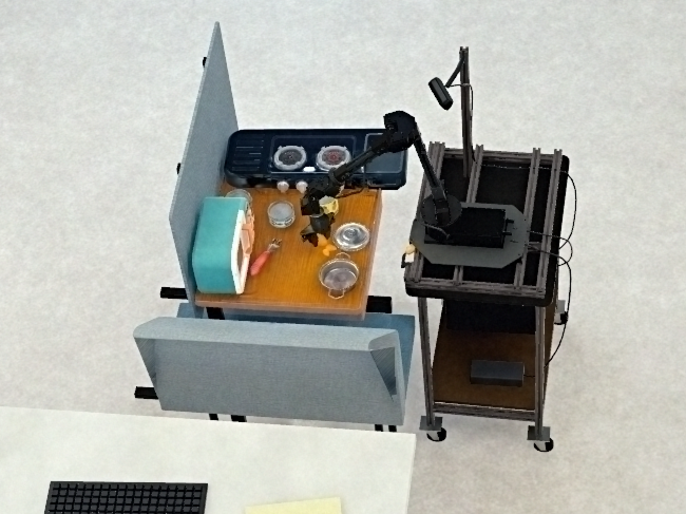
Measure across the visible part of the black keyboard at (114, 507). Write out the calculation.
Real span ~ 35.7 cm
Endpoints: (45, 507), (204, 509)
Span in pixels = sqrt((204 - 45)**2 + (509 - 507)**2) = 159 px
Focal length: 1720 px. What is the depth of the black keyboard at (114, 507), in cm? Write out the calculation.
Depth = focal length * real span / span in pixels = 1720 * 35.7 / 159 = 386.2 cm
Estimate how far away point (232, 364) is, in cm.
412.9
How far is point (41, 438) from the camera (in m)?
3.959
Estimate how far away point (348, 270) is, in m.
4.211
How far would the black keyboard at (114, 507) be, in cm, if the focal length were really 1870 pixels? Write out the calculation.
Depth = focal length * real span / span in pixels = 1870 * 35.7 / 159 = 419.9 cm
